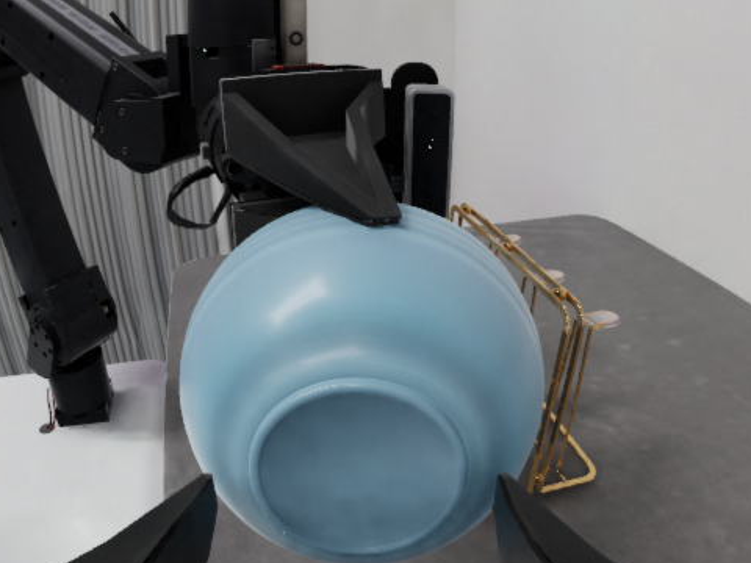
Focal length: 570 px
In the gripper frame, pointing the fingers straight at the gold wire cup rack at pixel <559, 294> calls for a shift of 124mm right and 37mm down.
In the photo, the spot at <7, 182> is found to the left of the gripper.
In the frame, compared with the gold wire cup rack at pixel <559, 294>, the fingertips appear lower.
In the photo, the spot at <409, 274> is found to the right of the gripper.
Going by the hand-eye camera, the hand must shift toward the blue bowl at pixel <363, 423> up.
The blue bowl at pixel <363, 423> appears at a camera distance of 131mm.
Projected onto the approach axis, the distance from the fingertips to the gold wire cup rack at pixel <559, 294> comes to 245mm.
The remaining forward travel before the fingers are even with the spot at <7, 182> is 297mm.
